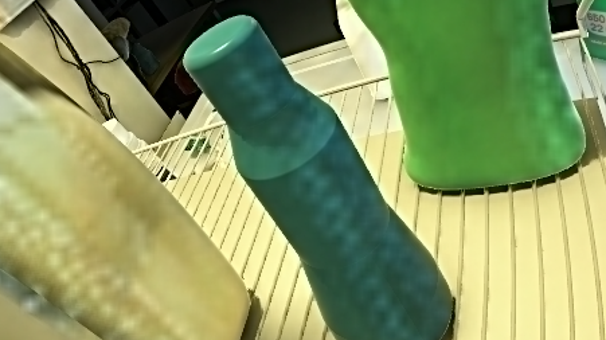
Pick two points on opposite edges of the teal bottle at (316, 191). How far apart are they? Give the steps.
Physical span: about 3.5 cm
Edges: (272, 218), (365, 163)
Span in pixels = sqrt((365 - 272)^2 + (218 - 163)^2) = 108 px
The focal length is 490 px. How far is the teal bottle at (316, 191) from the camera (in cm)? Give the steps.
Distance from the camera = focal length * physical span / span in pixels = 490 * 3.5 / 108 = 15.9 cm
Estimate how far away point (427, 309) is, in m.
0.184
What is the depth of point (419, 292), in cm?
18.0
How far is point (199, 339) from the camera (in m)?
0.224
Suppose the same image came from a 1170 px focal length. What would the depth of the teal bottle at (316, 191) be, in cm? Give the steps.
Distance from the camera = focal length * physical span / span in pixels = 1170 * 3.5 / 108 = 37.9 cm
